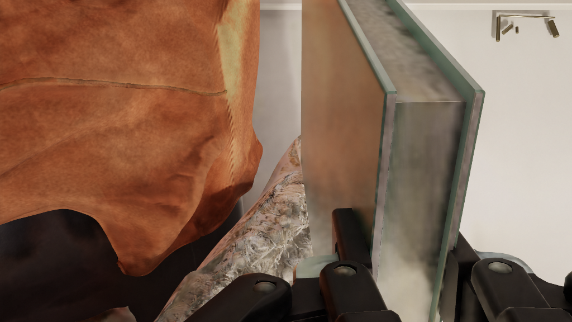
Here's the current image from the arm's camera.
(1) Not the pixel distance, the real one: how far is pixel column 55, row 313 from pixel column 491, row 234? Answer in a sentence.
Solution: The direct distance between pixel column 55, row 313 and pixel column 491, row 234 works out to 80.2 centimeters.
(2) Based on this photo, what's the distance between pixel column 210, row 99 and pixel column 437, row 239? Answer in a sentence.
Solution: distance from pixel column 210, row 99 to pixel column 437, row 239 is roughly 28.4 centimeters
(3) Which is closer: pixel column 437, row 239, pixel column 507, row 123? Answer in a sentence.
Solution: Looking at pixel column 437, row 239 and pixel column 507, row 123, what sits nearer the lens is pixel column 437, row 239.
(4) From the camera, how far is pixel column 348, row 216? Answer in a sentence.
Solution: The camera is separated from pixel column 348, row 216 by 15.9 centimeters.
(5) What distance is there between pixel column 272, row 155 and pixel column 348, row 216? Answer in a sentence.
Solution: The distance of pixel column 272, row 155 from pixel column 348, row 216 is about 92.5 centimeters.
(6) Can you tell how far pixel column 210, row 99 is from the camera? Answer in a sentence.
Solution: Measured from the camera, pixel column 210, row 99 is 40.0 centimeters away.
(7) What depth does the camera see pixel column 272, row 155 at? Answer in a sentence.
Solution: The camera's distance to pixel column 272, row 155 comes out to 108.2 centimeters.
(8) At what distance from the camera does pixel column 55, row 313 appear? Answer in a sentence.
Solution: Seen from the camera, pixel column 55, row 313 lies at a depth of 46.1 centimeters.
